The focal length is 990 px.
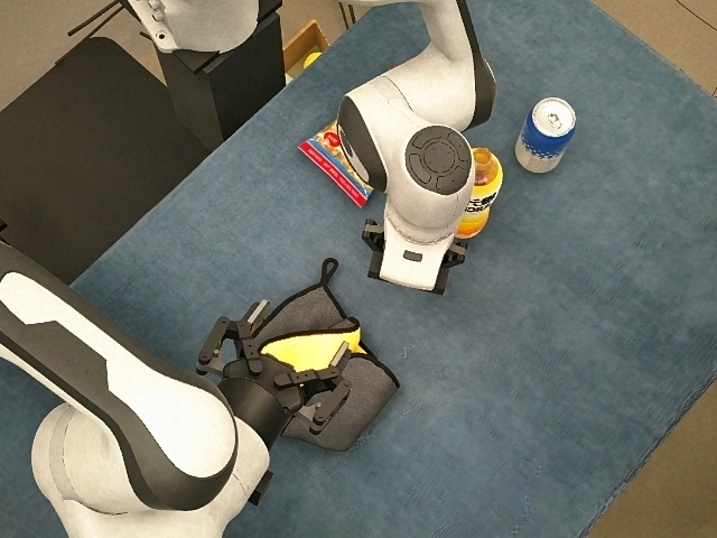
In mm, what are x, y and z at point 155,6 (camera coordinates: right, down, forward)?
(-278, -360, 1369)

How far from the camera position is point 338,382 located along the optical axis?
97.0 cm

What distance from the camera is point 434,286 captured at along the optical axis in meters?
1.120

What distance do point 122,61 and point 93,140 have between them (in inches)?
7.30

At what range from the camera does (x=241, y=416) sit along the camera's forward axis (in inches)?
34.75

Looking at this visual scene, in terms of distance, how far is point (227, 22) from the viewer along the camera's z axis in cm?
138.3

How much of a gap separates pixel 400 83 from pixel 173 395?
0.472 metres

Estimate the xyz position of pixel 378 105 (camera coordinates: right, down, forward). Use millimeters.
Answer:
(21, -170, 1037)

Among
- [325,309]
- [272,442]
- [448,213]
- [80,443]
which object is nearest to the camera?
[80,443]

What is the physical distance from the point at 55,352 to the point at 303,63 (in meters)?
1.411

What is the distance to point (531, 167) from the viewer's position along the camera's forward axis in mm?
1363

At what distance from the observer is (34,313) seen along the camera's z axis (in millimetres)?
674

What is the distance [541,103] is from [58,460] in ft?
2.612

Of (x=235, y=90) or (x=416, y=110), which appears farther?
(x=235, y=90)

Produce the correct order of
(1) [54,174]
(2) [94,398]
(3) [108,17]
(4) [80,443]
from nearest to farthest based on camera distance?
(2) [94,398], (4) [80,443], (1) [54,174], (3) [108,17]

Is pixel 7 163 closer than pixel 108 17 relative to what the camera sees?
Yes

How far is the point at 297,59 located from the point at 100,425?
1.417 meters

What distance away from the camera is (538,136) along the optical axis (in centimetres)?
128.6

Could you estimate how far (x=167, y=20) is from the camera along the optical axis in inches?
53.87

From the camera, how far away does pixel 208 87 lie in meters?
1.468

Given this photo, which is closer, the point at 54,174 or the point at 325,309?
the point at 325,309

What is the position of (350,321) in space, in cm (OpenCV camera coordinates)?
(-1.1, 6.6, 125.7)

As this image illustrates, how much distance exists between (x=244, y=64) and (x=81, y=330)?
866 millimetres
